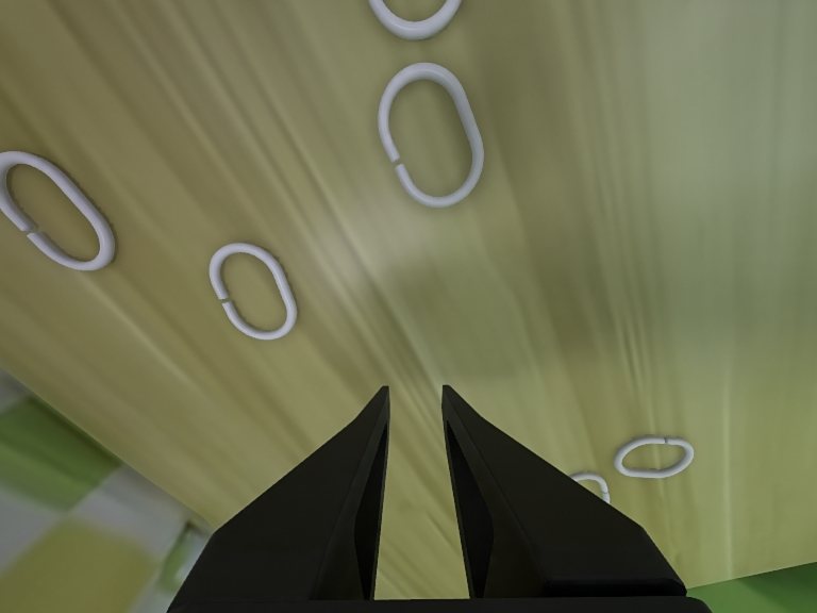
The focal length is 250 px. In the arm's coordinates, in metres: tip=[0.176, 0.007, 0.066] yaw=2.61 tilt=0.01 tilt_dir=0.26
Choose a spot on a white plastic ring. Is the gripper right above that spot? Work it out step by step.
White plastic ring: at (289, 308)
Spot straight below the gripper: (414, 349)
Error right in the picture ~ -0.067 m
Error up in the picture ~ 0.031 m
Picture right, in the arm's axes = (cos(yaw), sin(yaw)) = (cos(2.61), sin(2.61)) = (-0.862, 0.507)
Picture up, in the arm's axes = (-sin(yaw), cos(yaw)) = (-0.507, -0.862)
Move = error right * picture right + error up * picture up = -0.067 * (-0.862, 0.507) + 0.031 * (-0.507, -0.862) = (0.042, -0.061) m
Goal = tip + move = (0.176, 0.007) + (0.042, -0.061) = (0.218, -0.054) m
Distance to move = sqrt(0.042**2 + (-0.061)**2) = 0.074 m
Lined up (within 0.02 m)? 0.074 >= 0.02, so no
